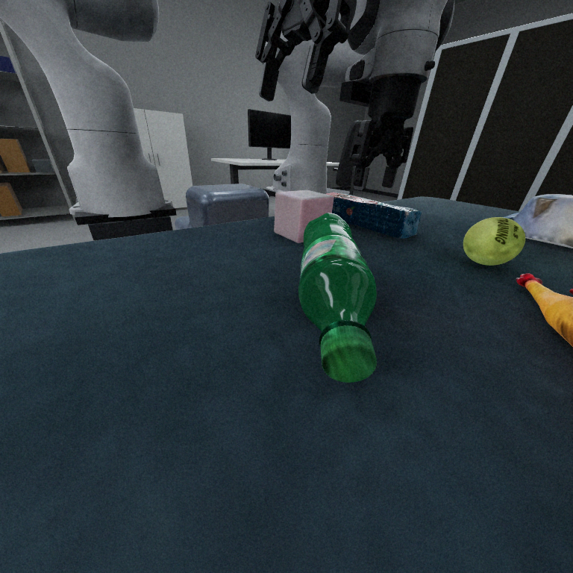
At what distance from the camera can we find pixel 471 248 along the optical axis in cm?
33.8

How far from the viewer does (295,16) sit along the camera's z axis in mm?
279

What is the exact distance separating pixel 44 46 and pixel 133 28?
0.445 ft

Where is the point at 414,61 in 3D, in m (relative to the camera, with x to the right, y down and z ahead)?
(0.183, -0.321, 0.344)

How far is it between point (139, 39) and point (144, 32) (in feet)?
0.07

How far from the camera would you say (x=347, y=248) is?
8.11 inches

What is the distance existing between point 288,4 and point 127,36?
0.32 metres

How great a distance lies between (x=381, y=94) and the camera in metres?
0.38

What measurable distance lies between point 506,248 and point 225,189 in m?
0.61

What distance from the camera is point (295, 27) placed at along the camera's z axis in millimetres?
282

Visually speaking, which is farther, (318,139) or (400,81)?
(318,139)

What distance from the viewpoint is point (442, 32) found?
40.7 cm

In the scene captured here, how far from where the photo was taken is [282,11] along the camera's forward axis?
28.5 cm

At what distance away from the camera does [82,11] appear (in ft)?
1.17

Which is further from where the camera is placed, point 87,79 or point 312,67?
point 87,79

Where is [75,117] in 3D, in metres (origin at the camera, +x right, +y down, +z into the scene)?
(-0.343, -0.275, 0.392)

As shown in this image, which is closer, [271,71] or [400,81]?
[271,71]
